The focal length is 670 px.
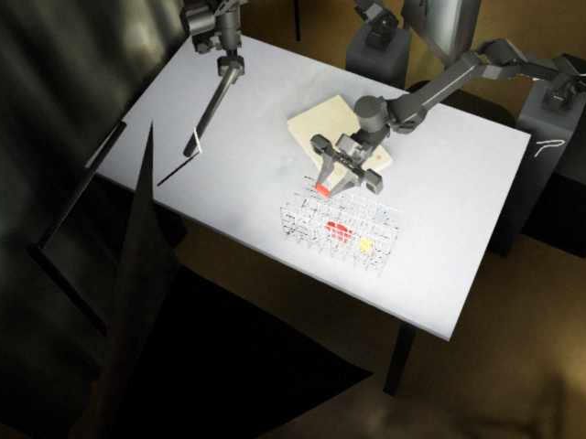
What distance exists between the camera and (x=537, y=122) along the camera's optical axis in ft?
5.663

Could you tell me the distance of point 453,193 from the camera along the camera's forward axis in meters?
1.623

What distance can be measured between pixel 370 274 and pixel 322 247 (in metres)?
0.126

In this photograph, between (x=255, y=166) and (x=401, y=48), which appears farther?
(x=401, y=48)

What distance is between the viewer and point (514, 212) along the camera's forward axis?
2.104m

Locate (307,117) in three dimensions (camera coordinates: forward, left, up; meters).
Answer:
(1.716, -0.036, 0.261)

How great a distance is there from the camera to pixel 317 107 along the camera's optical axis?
173.0 centimetres

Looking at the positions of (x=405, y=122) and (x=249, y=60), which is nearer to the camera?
(x=405, y=122)

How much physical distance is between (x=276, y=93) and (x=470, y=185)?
565 millimetres

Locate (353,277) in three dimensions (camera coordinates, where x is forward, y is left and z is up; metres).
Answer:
(1.531, -0.139, -0.133)

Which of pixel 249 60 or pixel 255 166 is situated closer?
pixel 255 166

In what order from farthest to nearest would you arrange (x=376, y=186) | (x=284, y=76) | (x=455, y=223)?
1. (x=284, y=76)
2. (x=455, y=223)
3. (x=376, y=186)

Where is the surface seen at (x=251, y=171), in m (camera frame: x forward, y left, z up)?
(1.682, 0.104, 0.120)

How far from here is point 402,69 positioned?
1957 millimetres

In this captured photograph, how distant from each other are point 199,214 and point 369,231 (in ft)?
1.354

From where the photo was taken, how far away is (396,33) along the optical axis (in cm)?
188.1

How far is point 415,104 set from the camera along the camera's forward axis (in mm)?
1455

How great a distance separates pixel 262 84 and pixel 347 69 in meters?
0.271

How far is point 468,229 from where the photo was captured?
1575mm

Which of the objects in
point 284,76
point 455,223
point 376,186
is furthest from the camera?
point 284,76

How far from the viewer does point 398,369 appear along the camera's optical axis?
188.4cm

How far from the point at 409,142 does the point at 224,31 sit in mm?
537

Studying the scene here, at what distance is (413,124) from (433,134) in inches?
10.28
